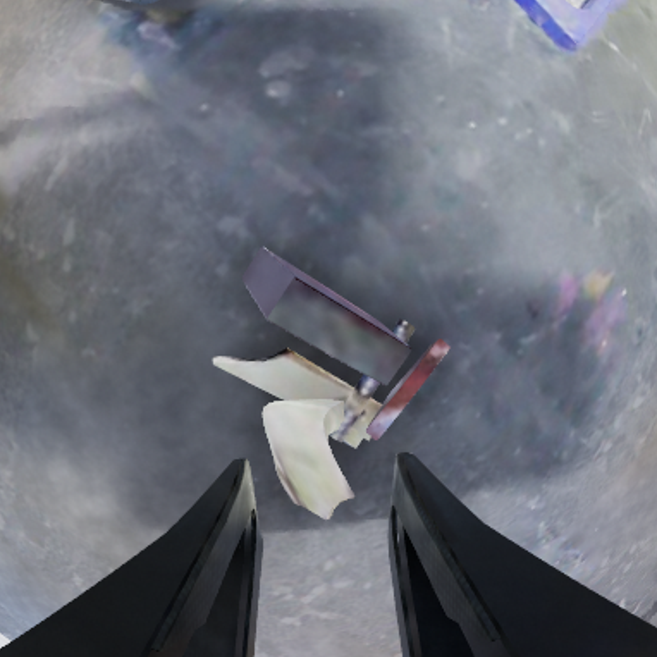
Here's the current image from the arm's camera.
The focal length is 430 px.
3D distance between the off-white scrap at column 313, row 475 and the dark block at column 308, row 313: 0.042 m
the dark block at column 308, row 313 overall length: 0.041 m
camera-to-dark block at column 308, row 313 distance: 0.079 m
